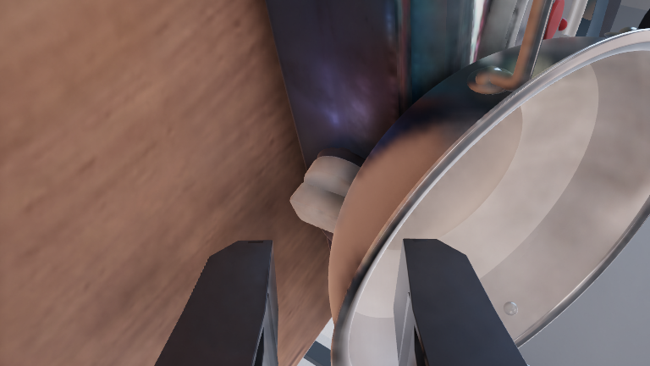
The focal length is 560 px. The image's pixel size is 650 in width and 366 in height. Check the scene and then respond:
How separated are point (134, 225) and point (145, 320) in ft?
0.093

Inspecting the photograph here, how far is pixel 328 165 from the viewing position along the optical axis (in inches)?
5.65

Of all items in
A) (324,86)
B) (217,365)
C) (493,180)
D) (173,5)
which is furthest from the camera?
(493,180)

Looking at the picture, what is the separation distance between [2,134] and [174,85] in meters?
0.035

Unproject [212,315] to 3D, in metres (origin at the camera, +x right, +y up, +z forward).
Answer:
(-0.018, -0.021, 0.089)

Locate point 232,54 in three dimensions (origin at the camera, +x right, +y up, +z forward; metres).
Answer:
(-0.021, 0.029, 0.126)

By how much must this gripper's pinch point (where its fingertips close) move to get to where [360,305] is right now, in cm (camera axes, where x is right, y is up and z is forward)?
(0.6, -1.3, 2.8)

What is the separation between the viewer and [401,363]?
0.104 meters

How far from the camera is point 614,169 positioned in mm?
146

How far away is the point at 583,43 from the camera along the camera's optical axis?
9.6 cm

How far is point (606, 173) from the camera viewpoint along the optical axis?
0.148m

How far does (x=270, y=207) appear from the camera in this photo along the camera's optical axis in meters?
0.164

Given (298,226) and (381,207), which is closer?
(381,207)

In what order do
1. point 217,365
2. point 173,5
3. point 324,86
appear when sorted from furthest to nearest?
point 324,86, point 173,5, point 217,365

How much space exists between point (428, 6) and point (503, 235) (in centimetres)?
8.1

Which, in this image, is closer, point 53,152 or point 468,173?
point 53,152

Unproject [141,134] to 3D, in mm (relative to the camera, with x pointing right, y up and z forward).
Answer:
(-37, 10, 113)

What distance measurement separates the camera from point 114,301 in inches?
4.89

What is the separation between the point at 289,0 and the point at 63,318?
3.13 inches

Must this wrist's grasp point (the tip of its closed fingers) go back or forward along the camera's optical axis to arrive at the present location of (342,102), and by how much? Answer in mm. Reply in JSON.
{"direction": "forward", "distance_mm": 21}

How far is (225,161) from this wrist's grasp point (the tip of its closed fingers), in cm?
4.5

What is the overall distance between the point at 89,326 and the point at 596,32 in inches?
9.03

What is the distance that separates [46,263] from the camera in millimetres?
105

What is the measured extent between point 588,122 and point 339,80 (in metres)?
0.065

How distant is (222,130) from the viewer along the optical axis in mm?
133

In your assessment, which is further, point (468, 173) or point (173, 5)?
point (468, 173)

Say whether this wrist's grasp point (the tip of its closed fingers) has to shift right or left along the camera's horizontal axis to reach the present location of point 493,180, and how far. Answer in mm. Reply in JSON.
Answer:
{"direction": "right", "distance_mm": 43}
